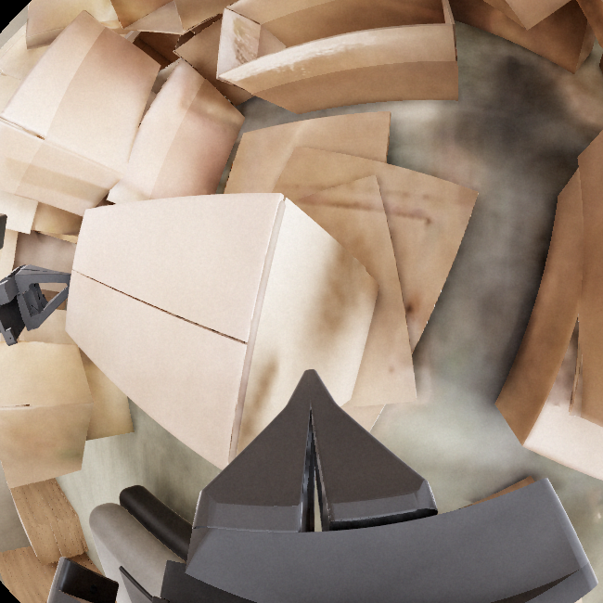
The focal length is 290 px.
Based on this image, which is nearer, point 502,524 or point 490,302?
point 502,524

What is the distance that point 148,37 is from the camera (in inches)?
16.48

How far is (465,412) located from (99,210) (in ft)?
1.367

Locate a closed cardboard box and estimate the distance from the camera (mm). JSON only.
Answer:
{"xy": [214, 314], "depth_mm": 126}

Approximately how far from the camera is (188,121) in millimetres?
375

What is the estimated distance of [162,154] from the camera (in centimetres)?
35.8

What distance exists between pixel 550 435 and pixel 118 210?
0.360m

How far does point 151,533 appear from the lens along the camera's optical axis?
329 millimetres

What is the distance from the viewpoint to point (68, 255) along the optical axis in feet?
2.343

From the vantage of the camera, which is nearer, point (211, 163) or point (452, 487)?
point (452, 487)

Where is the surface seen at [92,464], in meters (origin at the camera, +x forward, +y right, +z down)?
(0.644, -0.670, 0.504)

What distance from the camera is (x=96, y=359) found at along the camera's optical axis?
19.0 cm

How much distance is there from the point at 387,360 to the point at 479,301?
0.397 feet

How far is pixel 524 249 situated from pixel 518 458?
0.772 feet

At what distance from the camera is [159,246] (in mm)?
152

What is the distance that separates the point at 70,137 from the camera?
0.217 m

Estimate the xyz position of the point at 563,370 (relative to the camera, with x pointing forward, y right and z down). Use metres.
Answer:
(0.133, 0.175, 0.046)

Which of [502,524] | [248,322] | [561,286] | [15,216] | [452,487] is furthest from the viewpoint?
[15,216]

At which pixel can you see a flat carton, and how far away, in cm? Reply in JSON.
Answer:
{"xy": [420, 213], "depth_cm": 28.2}
